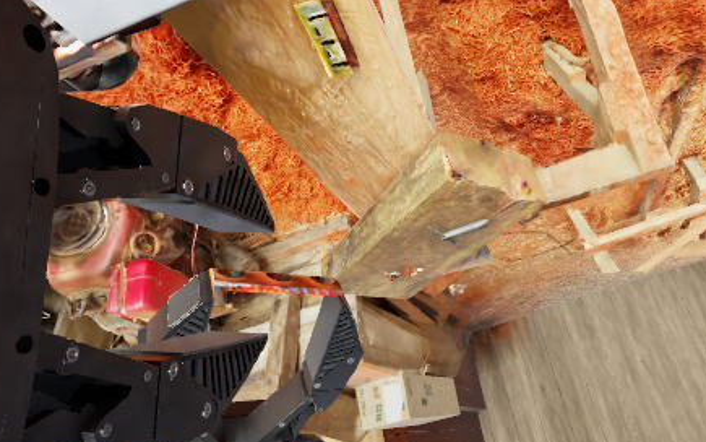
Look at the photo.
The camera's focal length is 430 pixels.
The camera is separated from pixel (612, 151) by 83.7 cm.
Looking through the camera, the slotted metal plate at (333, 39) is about 42.3 cm away.
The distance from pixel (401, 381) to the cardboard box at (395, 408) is 12.3 cm.
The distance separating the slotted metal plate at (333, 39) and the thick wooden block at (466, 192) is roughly 23.6 cm.
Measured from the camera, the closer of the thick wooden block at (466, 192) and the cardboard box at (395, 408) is the thick wooden block.
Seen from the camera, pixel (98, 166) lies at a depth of 12.3 cm.
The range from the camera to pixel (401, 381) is 183.9 cm.
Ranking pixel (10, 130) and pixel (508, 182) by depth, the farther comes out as pixel (508, 182).
